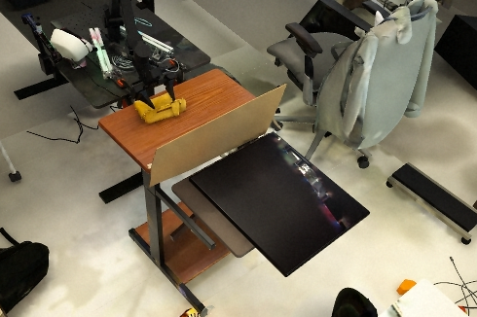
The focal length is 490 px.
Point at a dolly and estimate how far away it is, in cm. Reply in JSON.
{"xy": [429, 196], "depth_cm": 267.5}
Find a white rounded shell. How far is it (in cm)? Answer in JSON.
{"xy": [77, 52], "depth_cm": 200.3}
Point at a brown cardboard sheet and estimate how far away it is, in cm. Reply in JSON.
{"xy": [243, 116], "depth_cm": 182.7}
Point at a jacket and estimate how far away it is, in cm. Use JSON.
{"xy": [375, 107], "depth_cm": 234.6}
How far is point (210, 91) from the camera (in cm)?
203.6
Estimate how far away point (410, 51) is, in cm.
226.9
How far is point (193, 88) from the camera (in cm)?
203.8
